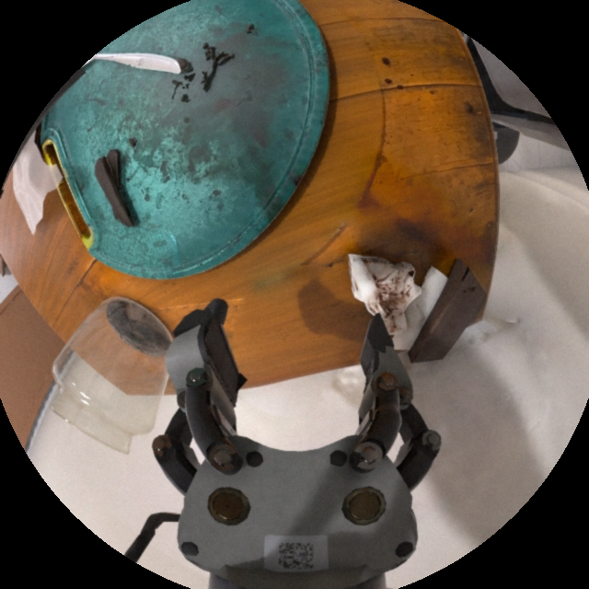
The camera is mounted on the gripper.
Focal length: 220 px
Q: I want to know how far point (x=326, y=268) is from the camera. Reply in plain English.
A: Estimated at 18.9 centimeters.
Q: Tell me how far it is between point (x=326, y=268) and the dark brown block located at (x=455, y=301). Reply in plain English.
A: Around 13.5 centimeters.
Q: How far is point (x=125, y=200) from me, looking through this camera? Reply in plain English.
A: Roughly 13.7 centimeters from the viewpoint.
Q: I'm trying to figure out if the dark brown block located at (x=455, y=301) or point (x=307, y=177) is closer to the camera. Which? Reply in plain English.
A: Point (x=307, y=177) is in front.
